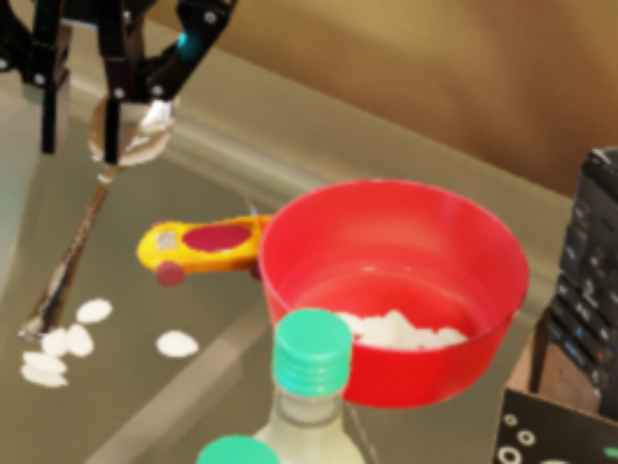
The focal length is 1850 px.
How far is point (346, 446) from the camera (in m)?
0.632
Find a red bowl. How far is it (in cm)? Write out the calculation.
Pixel: (320, 236)
Edges: (304, 193), (483, 372)
Apparent span = √((483 − 304)² + (372 − 193)²) = 253 px
Physical span ≈ 12.0 cm
Depth = focal length × physical span / apparent span = 1850 × 12.0 / 253 = 87.7 cm
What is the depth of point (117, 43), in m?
0.825
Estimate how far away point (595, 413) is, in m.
0.671
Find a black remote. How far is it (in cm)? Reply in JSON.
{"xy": [602, 346], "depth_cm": 65.6}
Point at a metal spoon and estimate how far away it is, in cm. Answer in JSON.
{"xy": [141, 145], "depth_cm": 95.6}
